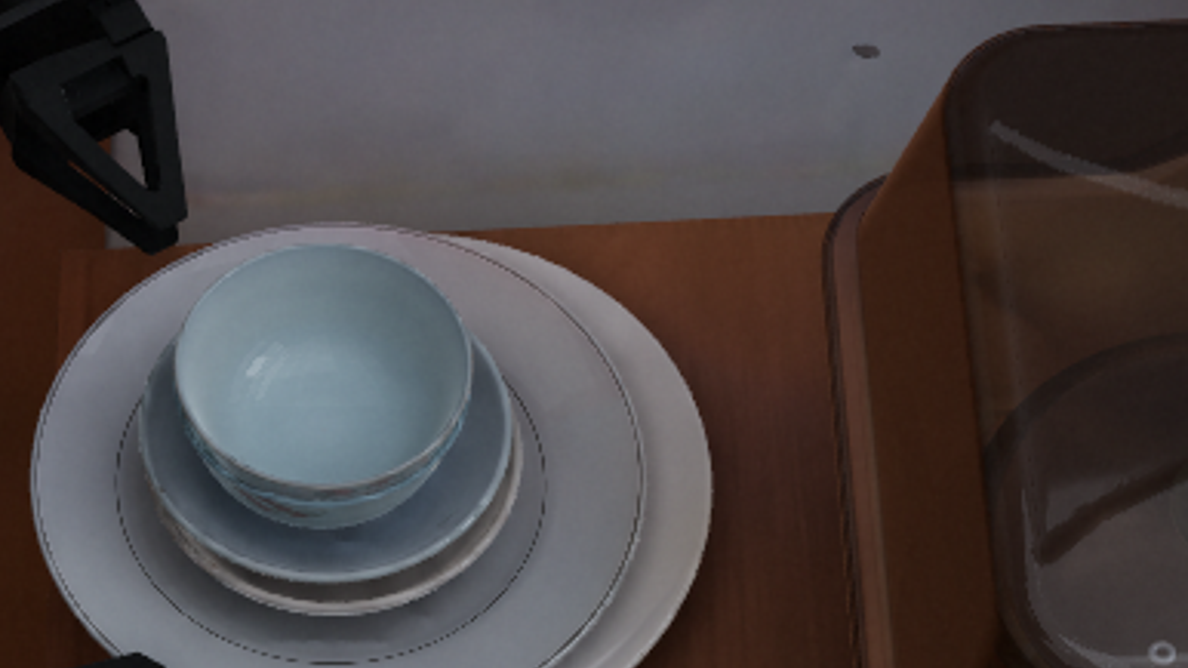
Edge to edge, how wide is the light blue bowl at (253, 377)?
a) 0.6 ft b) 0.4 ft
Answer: b)
